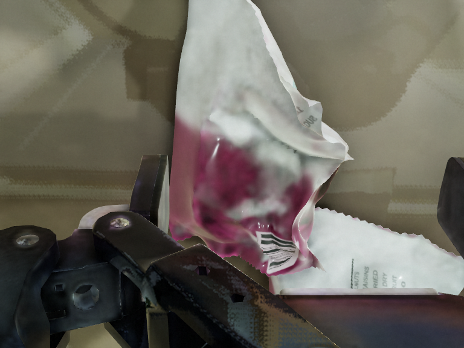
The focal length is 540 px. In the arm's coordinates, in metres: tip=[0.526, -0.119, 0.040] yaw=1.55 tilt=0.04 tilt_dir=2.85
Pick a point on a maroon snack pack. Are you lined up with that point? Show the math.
Maroon snack pack: pixel (254, 119)
Where the gripper would land: (294, 153)
Offset right in the image ≈ -0.014 m
Offset up in the image ≈ 0.013 m
Image right, in the arm's axes = (cos(yaw), sin(yaw)) = (cos(1.55), sin(1.55)) = (0.021, 1.000)
Image up, in the arm's axes = (-sin(yaw), cos(yaw)) = (-1.000, 0.021)
Move = offset right × image right + offset up × image up = -0.014 × (0.021, 1.000) + 0.013 × (-1.000, 0.021) = (-0.013, -0.014) m
New position = tip + move = (0.526, -0.119) + (-0.013, -0.014) = (0.513, -0.133) m
Length of the move = √((-0.013)² + (-0.014)²) = 0.019 m
Lined up (within 0.02 m)? 0.019 < 0.02, so yes
